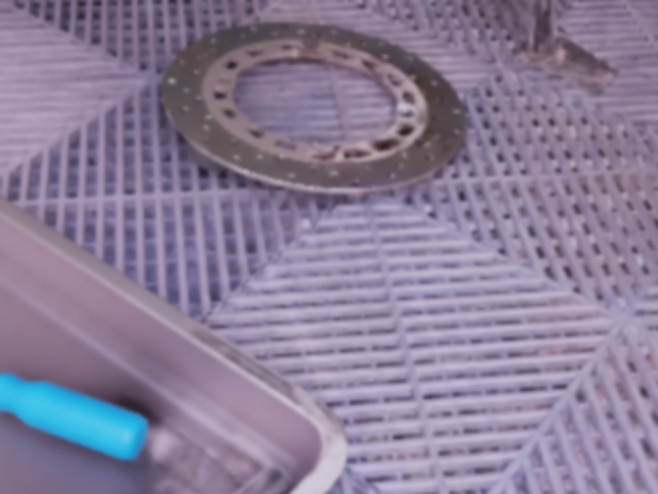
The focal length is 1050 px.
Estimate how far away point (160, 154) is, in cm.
76.2
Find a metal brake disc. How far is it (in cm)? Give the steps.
Location: (203, 128)
Edges: (162, 82), (465, 133)
Span in pixels = sqrt((465 - 162)^2 + (133 - 82)^2) = 307 px
Real span ≈ 22.7 cm
Depth = focal length * real span / span in pixels = 1050 * 22.7 / 307 = 77.6 cm
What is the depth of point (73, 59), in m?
0.848
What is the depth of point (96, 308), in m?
0.613
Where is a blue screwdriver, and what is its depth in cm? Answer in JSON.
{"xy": [124, 434], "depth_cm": 54.3}
